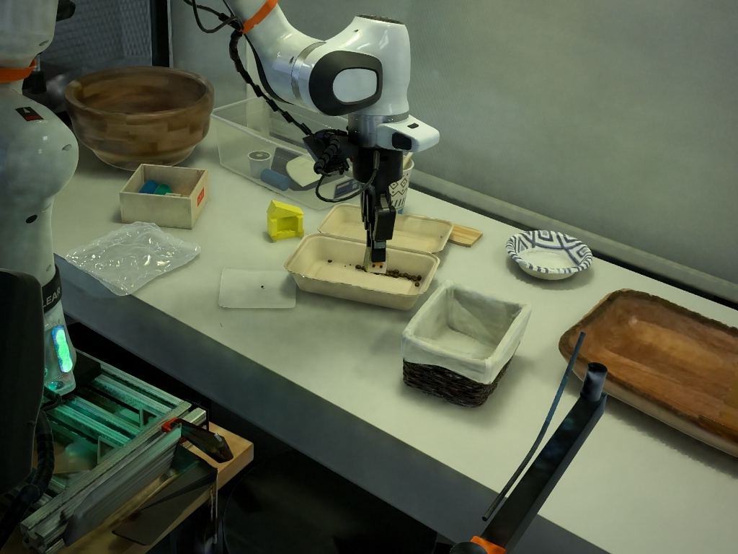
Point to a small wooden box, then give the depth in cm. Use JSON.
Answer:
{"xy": [184, 211], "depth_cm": 175.2}

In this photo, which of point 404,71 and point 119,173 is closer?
point 404,71

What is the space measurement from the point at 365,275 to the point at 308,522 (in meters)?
0.427

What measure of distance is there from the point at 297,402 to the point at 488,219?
652 millimetres

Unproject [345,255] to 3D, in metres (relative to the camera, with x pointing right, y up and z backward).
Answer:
(-0.041, 0.037, -1.684)

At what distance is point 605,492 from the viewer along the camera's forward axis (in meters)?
1.224

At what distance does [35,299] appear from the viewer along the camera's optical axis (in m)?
1.016

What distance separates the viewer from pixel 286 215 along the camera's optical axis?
173.5 centimetres

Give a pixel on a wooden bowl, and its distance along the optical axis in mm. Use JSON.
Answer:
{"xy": [164, 107], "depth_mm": 2104}

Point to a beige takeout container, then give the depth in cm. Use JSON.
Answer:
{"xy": [421, 232], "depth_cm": 179.8}

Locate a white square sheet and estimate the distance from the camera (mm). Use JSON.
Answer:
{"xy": [280, 288], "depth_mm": 1605}

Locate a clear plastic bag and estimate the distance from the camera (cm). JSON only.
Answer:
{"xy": [153, 249], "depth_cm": 164.5}

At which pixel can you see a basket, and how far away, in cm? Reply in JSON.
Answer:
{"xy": [446, 345], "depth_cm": 147.7}

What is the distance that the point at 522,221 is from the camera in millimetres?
1930

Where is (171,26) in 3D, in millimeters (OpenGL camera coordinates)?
(-462, 585, -2250)

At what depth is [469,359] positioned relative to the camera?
1308 mm

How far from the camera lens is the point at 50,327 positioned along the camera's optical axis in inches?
48.13

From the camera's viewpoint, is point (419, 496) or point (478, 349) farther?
point (478, 349)

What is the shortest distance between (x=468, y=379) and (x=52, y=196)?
59.4cm

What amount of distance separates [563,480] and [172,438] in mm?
498

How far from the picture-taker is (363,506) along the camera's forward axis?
5.462 ft

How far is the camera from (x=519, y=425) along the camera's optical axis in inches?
52.42

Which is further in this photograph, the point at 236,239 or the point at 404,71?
the point at 236,239
